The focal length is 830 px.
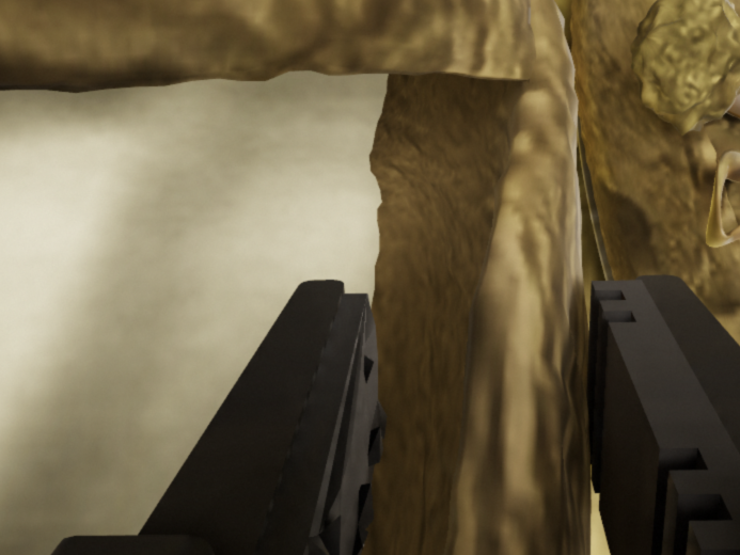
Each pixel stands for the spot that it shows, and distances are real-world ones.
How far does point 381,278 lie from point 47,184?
0.143 ft

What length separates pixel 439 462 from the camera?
0.080 metres

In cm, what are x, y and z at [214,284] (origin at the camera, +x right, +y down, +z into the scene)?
(-1.9, 0.1, 10.2)

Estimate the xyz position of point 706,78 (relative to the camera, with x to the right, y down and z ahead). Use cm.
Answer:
(5.4, -3.2, 12.9)

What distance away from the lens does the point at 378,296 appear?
10.5 cm

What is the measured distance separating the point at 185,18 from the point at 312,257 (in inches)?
2.18

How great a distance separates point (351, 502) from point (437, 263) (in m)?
0.050

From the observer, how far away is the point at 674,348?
2.10 inches

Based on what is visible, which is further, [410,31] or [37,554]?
[37,554]

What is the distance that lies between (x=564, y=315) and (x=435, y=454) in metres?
0.027

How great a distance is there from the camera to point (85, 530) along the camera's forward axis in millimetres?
86

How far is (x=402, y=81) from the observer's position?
129mm

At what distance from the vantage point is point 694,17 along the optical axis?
5.05 inches

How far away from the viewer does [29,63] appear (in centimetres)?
5.6

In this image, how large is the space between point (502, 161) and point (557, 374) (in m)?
0.034

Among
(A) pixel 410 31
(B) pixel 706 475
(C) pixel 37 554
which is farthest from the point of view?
(C) pixel 37 554

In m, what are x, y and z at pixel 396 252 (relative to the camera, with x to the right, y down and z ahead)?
(0.003, -0.003, 0.106)

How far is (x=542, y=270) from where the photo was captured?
0.061m

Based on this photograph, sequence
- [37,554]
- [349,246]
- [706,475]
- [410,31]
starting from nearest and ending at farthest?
[706,475], [410,31], [37,554], [349,246]

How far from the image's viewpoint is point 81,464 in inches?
3.49

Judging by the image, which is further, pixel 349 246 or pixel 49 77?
pixel 349 246

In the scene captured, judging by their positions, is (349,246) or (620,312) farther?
(349,246)
